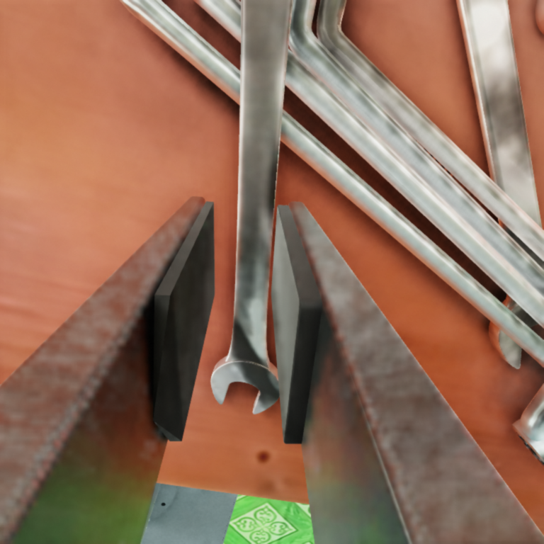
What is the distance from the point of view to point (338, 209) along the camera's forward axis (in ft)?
0.37

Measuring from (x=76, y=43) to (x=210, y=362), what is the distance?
109 mm

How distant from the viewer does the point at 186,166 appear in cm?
10.5

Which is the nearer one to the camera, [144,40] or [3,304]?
[144,40]

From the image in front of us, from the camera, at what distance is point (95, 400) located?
28mm

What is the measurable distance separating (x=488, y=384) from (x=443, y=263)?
7.2 cm

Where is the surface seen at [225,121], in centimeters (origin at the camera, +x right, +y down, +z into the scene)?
(-1.4, -4.6, 10.2)

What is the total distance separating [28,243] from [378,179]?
0.12m

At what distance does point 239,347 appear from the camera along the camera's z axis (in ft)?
0.38

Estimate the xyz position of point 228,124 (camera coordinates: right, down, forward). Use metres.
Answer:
(-0.013, -0.045, 0.102)

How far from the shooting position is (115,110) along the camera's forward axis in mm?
99

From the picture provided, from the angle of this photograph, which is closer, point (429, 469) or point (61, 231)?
point (429, 469)

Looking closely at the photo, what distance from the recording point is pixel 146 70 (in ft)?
0.32

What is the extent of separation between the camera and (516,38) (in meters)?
0.10

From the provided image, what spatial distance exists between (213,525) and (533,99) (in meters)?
0.88

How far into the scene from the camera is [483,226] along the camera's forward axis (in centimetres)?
10.0

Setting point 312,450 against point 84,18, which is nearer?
point 312,450
